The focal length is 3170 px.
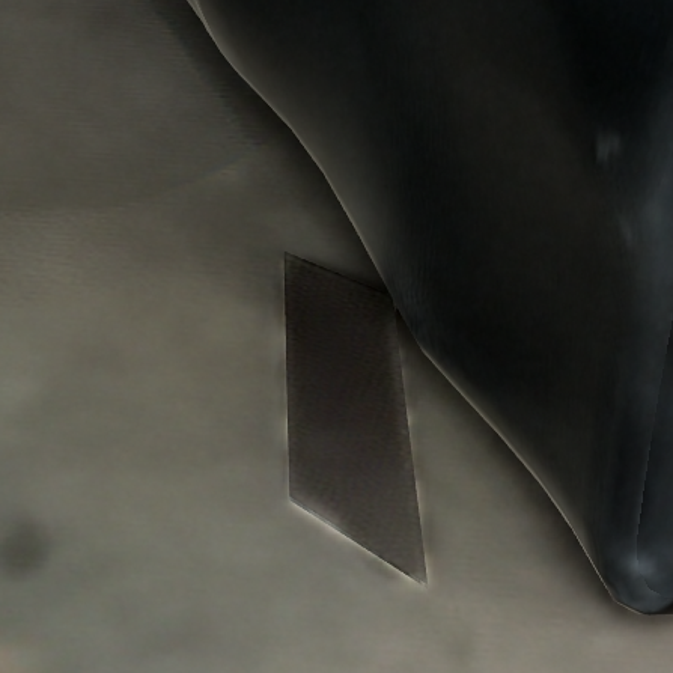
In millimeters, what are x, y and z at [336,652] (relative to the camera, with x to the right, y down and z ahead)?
(0, 44, 441)

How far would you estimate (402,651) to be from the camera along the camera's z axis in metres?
0.442

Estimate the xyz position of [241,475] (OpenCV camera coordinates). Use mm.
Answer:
(-14, 21, 475)

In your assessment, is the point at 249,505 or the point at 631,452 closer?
the point at 631,452

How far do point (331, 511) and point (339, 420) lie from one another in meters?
0.023

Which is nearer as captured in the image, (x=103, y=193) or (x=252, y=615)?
(x=252, y=615)

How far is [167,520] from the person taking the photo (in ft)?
1.525

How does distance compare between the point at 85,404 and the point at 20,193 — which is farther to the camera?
the point at 20,193

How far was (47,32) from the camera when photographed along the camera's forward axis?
1.919 feet

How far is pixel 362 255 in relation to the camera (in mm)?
526

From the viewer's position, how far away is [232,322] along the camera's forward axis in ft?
1.667

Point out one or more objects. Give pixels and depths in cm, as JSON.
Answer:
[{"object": "dark flat parallelogram", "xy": [336, 449], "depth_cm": 47.8}]

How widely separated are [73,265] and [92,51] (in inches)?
2.83

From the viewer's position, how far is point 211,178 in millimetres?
544

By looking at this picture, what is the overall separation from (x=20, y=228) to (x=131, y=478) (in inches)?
2.84

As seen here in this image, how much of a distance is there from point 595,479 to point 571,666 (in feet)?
0.086

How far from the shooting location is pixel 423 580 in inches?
17.82

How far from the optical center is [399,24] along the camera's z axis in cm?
49.1
